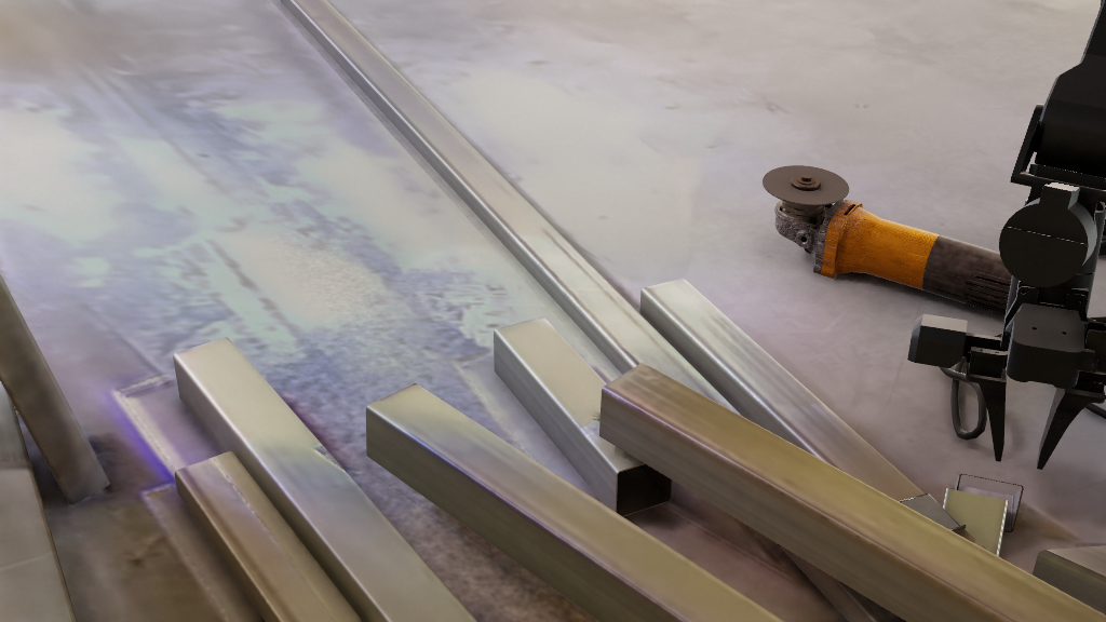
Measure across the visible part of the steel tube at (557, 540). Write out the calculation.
Real size: about 6.7 cm
Endpoints: (535, 576), (588, 494)
Size in the image = sqrt((588 - 535)^2 + (576 - 494)^2) = 98 px
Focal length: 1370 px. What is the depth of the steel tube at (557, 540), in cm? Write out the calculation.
Depth = focal length * real size / size in the image = 1370 * 6.7 / 98 = 93.7 cm
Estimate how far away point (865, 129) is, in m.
1.698
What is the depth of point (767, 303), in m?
1.341
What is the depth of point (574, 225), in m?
1.477
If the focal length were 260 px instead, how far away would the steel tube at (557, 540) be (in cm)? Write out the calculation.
Depth = focal length * real size / size in the image = 260 * 6.7 / 98 = 17.8 cm
